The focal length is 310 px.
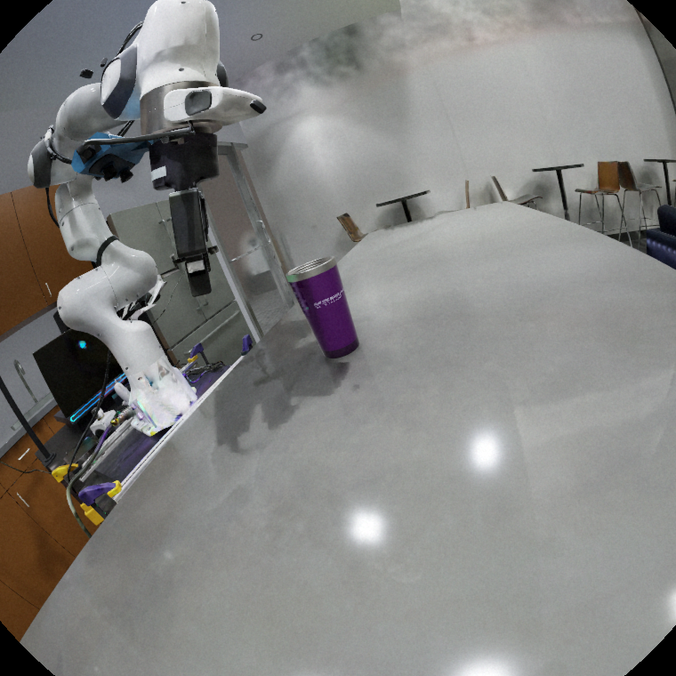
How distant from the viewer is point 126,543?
249 millimetres

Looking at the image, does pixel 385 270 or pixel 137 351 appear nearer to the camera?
pixel 137 351

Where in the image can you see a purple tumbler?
(321, 315)

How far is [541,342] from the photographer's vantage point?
344 mm

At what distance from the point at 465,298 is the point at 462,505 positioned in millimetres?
428

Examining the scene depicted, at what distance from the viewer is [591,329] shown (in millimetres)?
317

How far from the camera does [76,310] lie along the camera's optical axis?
448 millimetres

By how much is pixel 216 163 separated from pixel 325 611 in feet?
1.328

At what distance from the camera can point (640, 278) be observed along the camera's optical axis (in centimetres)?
35.5

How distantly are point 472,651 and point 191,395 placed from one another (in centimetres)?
71.1

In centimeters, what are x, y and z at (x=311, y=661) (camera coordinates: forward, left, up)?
(12.1, 1.8, -21.7)

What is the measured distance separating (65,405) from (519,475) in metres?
1.284

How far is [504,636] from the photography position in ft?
0.329

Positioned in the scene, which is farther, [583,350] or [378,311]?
[378,311]

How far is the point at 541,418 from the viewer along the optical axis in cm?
24.5

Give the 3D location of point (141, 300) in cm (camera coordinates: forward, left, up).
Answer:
(107.5, 81.0, 15.5)

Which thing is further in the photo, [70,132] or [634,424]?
[70,132]

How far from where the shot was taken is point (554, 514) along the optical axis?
160 millimetres
